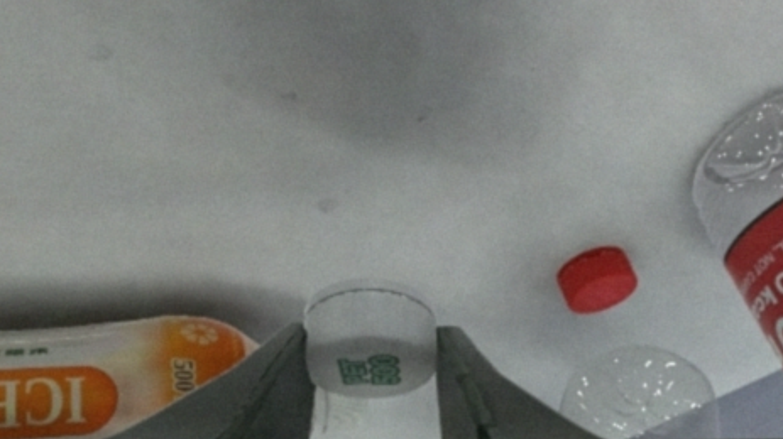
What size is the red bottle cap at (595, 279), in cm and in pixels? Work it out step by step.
Real span ≈ 3.1 cm
Opposite edges: (563, 296), (630, 263)
Span in pixels = √((630 - 563)² + (296 - 263)²) = 75 px
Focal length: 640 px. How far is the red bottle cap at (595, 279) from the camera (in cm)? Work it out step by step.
Distance from the camera = focal length × real span / span in pixels = 640 × 3.1 / 75 = 26.5 cm
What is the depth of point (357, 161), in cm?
19.0
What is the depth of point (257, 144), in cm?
17.6
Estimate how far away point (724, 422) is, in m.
0.57
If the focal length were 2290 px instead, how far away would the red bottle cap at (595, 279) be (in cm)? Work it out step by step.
Distance from the camera = focal length × real span / span in pixels = 2290 × 3.1 / 75 = 94.7 cm
